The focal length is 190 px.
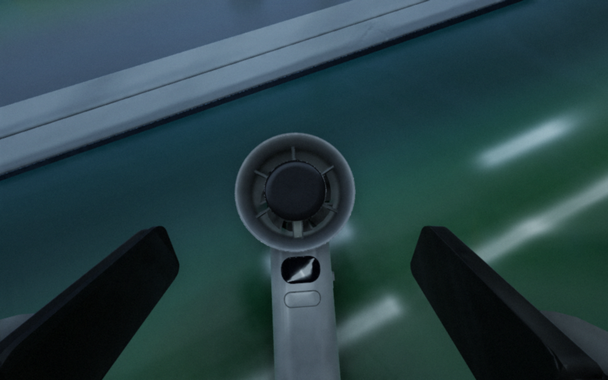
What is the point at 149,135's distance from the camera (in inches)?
6.59

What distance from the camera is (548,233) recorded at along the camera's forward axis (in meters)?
0.137

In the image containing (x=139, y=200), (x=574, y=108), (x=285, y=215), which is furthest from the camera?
(x=574, y=108)

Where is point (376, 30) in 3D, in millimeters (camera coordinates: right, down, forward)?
(78, -172, 200)

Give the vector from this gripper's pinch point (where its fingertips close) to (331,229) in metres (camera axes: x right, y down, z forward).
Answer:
(0.016, 0.004, 0.011)

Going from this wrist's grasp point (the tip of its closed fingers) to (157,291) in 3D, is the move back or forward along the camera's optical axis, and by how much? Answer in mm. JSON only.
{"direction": "back", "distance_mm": 19}

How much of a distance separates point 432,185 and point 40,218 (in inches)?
12.11

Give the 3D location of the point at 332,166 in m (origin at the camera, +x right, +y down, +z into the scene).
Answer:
(0.015, -0.012, 0.096)

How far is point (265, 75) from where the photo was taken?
18.0 cm

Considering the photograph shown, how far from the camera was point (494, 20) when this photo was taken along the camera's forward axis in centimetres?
21.8

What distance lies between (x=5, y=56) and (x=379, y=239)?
0.430 meters

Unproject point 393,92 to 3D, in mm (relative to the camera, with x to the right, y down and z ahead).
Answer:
(88, -95, 182)

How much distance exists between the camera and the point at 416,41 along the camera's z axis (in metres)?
0.207

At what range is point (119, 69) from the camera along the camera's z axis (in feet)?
0.643

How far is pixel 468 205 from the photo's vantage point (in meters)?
0.145

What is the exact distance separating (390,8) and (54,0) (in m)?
0.418

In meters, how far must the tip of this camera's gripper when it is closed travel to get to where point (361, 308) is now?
0.087

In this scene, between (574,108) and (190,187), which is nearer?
(190,187)

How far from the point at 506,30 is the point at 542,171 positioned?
0.589ft

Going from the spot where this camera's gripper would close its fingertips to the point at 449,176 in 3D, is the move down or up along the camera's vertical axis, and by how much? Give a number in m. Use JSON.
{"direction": "up", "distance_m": 0.026}

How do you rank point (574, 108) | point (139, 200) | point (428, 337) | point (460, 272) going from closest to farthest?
1. point (460, 272)
2. point (428, 337)
3. point (139, 200)
4. point (574, 108)

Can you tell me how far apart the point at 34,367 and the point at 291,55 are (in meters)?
0.232

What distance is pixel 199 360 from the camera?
0.374ft

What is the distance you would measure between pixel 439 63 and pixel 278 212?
23.6cm

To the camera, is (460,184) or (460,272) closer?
(460,272)

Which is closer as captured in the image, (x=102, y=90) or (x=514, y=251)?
(x=514, y=251)

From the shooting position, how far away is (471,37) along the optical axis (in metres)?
0.209
